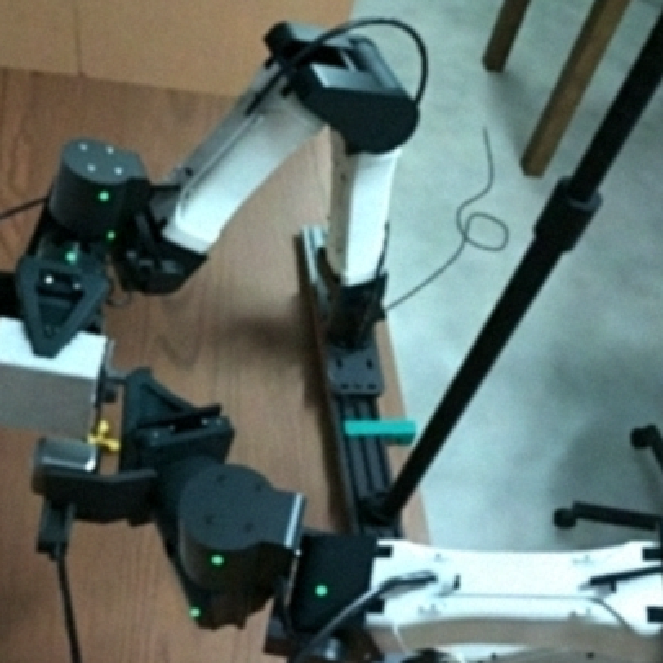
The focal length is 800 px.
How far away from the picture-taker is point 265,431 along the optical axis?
3.253 feet

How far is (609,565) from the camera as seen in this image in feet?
1.520

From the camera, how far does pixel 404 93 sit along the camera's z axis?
71.6 cm

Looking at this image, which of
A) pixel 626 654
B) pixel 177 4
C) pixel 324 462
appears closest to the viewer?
pixel 626 654

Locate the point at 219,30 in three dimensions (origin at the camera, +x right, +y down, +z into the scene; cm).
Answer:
(-17.2, -46.8, 130.8)

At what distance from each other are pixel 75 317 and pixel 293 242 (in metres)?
0.612

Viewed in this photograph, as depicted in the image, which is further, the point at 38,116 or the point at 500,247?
the point at 500,247

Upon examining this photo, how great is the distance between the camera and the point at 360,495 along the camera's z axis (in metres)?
0.921

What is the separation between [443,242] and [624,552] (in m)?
1.985

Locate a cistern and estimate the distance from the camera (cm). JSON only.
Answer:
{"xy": [30, 378], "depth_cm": 60.6}

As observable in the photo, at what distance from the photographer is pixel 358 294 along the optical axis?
936mm

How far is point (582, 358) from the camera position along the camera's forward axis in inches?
86.96

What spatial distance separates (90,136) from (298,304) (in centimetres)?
43.2

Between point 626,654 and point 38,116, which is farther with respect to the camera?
point 38,116

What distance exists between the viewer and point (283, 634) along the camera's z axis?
19.41 inches

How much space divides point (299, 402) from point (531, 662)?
0.520 metres

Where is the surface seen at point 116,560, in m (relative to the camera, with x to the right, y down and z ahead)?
(-0.229, 0.246, 0.854)

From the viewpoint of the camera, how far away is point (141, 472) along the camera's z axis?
0.540 meters
